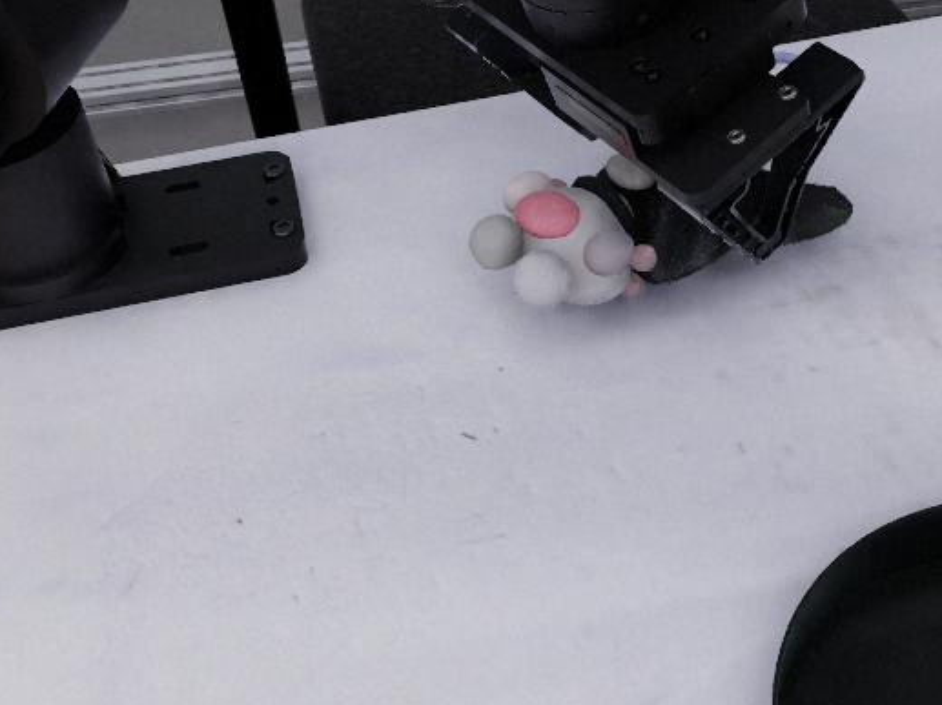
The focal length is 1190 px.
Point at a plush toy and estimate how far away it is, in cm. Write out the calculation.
Pixel: (633, 223)
Edges: (586, 174), (611, 298)
Apparent size = √((611 - 586)² + (298 - 174)²) = 126 px
True size ≈ 4.6 cm
Distance = focal length × true size / apparent size = 1190 × 4.6 / 126 = 43.4 cm
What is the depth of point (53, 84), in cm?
37.4
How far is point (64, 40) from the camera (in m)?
0.376
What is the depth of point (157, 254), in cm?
46.0
